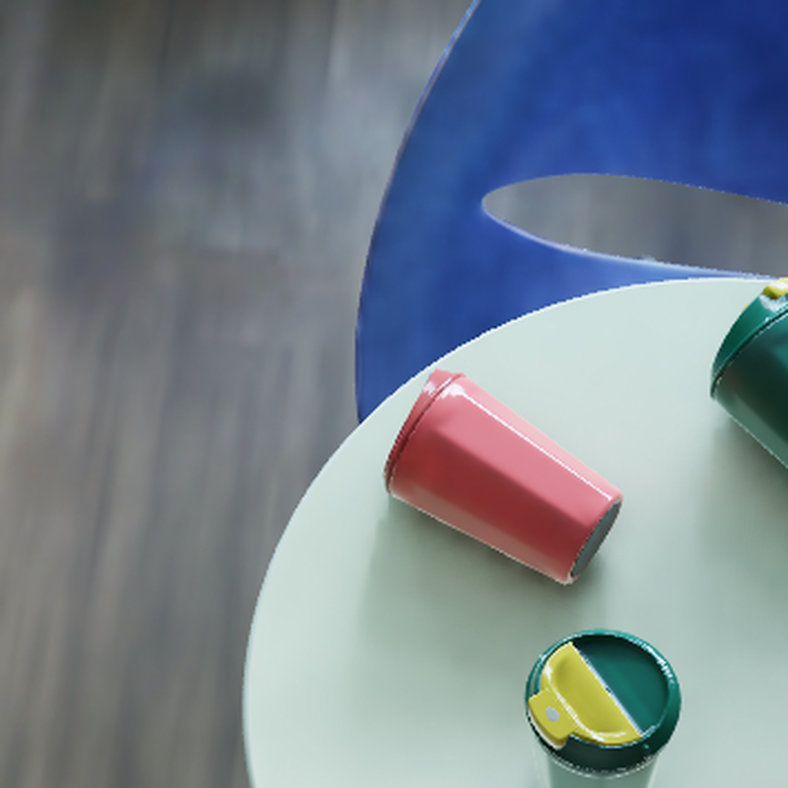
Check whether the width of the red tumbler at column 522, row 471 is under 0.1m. Yes
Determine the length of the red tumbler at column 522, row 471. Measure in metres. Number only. 0.14
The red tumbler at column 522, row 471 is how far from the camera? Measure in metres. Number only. 1.79
